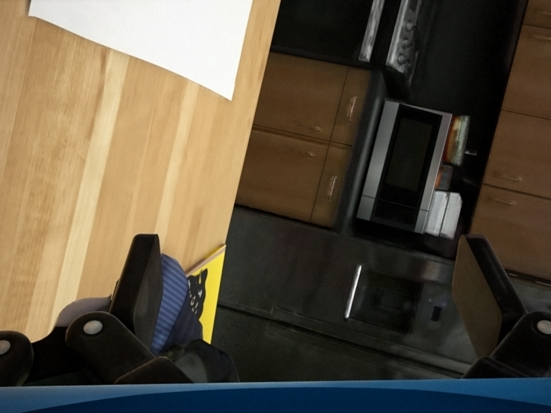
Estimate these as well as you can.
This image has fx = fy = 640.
the spot at pixel (159, 278) camera depth	0.19 m.
the spot at pixel (163, 29) camera depth	0.48 m.
the spot at pixel (230, 81) camera depth	0.64 m.
the spot at pixel (25, 137) camera depth	0.36 m.
